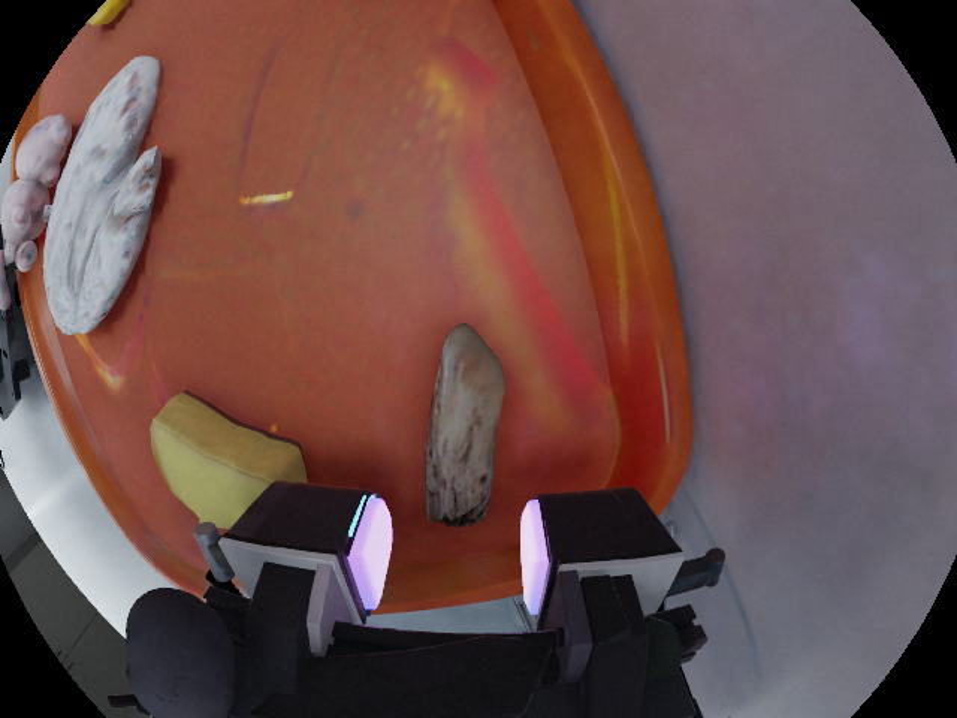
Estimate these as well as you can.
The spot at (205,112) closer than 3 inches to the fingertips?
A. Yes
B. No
B
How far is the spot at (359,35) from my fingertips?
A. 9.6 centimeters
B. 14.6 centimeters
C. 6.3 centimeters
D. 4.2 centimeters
B
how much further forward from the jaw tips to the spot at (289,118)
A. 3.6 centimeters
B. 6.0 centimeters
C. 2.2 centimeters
C
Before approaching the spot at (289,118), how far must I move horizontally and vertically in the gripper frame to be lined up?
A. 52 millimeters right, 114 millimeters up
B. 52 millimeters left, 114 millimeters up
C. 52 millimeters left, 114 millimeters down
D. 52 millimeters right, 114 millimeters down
B
